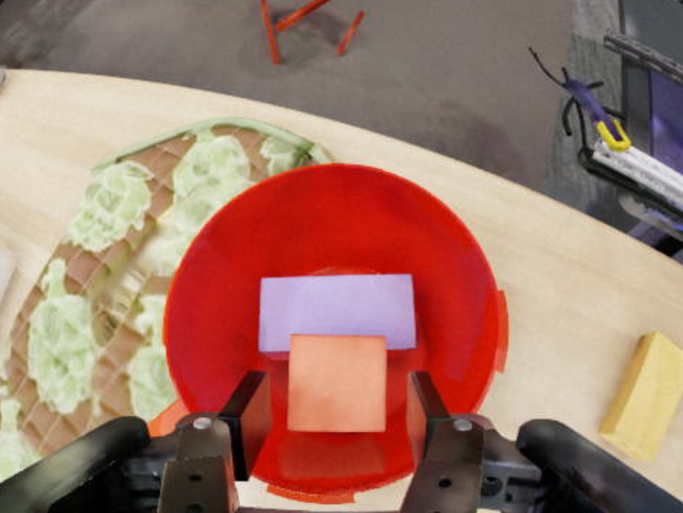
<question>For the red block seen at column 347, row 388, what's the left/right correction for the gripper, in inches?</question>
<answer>0.1 inches to the right.</answer>
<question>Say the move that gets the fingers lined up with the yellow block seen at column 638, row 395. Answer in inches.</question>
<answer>6.7 inches to the right and 1.3 inches down.</answer>
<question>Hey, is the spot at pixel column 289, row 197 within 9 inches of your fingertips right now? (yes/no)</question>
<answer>Yes.</answer>
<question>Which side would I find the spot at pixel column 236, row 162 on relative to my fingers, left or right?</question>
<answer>Left.</answer>
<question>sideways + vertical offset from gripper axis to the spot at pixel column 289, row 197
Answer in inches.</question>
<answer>1.1 inches to the left and 2.8 inches up.</answer>
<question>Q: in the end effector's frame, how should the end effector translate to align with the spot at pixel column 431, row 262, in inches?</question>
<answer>1.7 inches to the right and 1.5 inches up.</answer>
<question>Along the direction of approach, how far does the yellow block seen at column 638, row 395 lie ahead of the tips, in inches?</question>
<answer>2.2 inches.</answer>
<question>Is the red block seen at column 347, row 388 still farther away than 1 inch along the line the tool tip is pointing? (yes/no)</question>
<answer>No.</answer>
